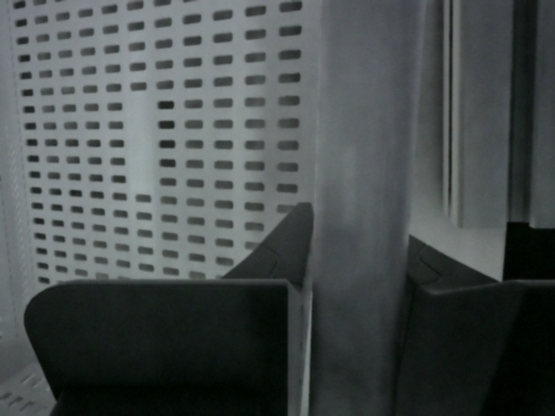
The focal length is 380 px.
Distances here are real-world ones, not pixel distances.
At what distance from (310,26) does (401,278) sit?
0.417 ft

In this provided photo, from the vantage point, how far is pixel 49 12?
0.202 meters

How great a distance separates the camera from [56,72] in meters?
0.206

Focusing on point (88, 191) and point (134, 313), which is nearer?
point (134, 313)

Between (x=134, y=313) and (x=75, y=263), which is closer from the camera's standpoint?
(x=134, y=313)

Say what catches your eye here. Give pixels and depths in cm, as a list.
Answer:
- white plastic basket (357, 231): 5.8 cm

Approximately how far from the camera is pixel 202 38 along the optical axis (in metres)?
0.172

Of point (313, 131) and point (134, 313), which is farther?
point (313, 131)

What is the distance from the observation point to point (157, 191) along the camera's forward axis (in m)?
0.194

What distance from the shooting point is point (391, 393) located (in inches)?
2.49

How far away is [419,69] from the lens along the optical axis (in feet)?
0.188

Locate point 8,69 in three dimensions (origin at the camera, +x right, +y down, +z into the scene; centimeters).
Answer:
(-15.7, -8.0, 21.9)

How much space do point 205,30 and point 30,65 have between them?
11.4 cm

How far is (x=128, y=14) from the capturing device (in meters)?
0.184

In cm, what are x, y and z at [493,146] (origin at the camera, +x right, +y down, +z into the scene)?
(7.5, -2.1, 13.1)

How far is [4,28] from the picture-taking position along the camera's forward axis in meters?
0.215

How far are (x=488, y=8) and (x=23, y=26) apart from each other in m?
0.231

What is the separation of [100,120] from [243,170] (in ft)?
0.288
